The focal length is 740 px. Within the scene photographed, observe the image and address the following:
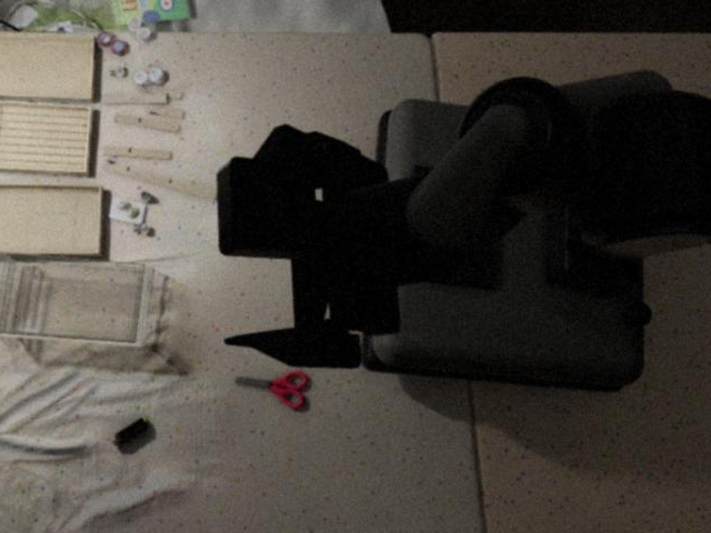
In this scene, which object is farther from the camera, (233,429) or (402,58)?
(402,58)

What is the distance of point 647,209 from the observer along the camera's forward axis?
0.30 m

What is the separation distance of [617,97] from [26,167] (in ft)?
4.06

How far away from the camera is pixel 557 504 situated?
138.1 cm

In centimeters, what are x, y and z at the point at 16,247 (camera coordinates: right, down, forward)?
(-60.8, -3.5, 131.4)

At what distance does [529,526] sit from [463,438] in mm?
201

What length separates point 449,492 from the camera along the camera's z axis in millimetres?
1353

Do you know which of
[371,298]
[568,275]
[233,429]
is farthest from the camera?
[233,429]

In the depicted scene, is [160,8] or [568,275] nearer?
[568,275]

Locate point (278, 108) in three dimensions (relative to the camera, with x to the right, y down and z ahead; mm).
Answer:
(-152, -311, 1448)

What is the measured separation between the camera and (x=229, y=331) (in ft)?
4.42

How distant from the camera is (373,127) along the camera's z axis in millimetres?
1471

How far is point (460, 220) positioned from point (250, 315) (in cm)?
104.3

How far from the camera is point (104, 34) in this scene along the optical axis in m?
1.41

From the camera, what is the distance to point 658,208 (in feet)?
0.99

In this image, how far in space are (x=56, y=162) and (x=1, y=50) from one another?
0.25m

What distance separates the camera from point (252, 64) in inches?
57.35
